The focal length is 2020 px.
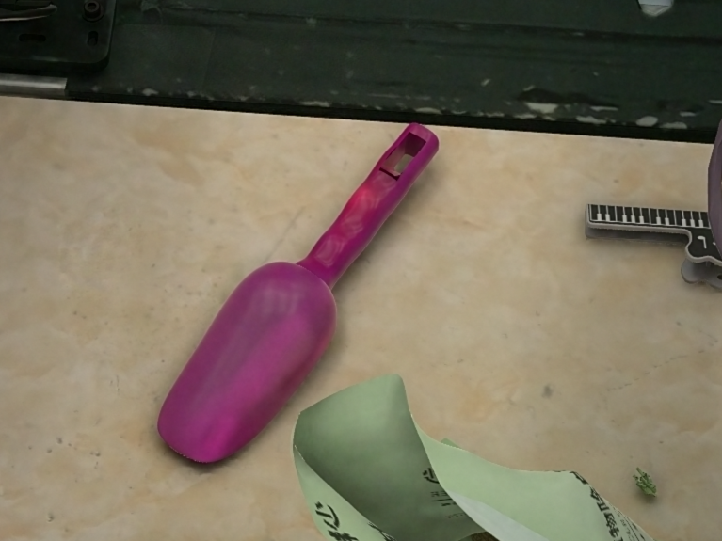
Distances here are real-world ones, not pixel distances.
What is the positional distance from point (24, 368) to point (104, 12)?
23.0 cm

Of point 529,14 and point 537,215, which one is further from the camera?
point 529,14

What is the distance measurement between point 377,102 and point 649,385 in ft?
0.762

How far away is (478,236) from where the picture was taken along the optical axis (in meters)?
1.118

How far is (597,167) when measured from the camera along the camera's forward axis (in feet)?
3.751

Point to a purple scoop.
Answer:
[251, 380]

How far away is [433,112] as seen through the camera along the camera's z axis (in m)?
1.161

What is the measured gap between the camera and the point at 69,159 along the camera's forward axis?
113.9 cm

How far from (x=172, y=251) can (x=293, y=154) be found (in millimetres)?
92

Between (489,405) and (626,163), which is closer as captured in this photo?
(489,405)

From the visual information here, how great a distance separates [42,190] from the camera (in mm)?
1128

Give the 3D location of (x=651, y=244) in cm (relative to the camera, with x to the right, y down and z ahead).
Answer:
(16.1, -1.5, 111.8)

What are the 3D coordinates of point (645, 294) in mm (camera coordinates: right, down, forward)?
(155, 13, 1102)

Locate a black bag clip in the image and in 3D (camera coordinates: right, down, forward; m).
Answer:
(697, 266), at (0.184, -0.002, 1.108)

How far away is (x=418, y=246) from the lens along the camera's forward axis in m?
1.115

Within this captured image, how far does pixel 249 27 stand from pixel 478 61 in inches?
5.37

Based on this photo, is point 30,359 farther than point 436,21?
No

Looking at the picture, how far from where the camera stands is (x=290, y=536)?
3.365 feet

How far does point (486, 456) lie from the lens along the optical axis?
105.1 centimetres
